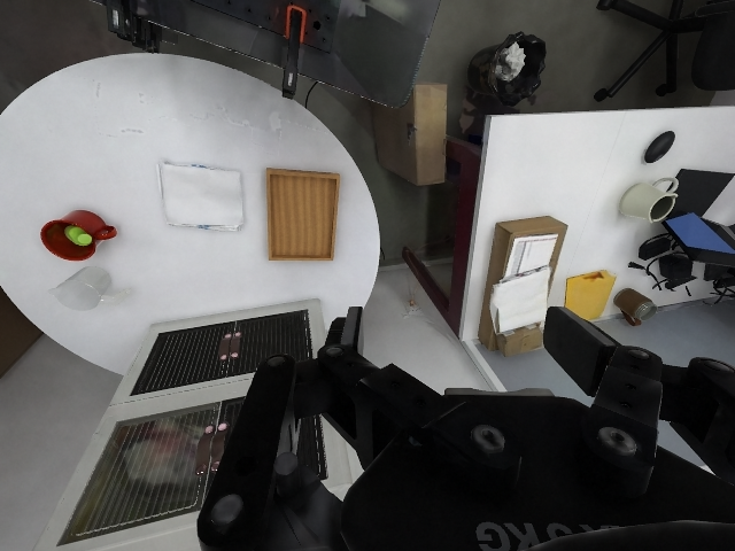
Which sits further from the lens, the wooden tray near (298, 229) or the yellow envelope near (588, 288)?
the yellow envelope
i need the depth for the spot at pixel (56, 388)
43.9 inches
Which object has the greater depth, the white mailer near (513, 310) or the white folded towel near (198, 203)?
the white mailer
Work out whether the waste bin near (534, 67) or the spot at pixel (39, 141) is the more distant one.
the waste bin near (534, 67)
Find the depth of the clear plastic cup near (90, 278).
28.9 inches
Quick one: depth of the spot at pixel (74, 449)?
36.5 inches
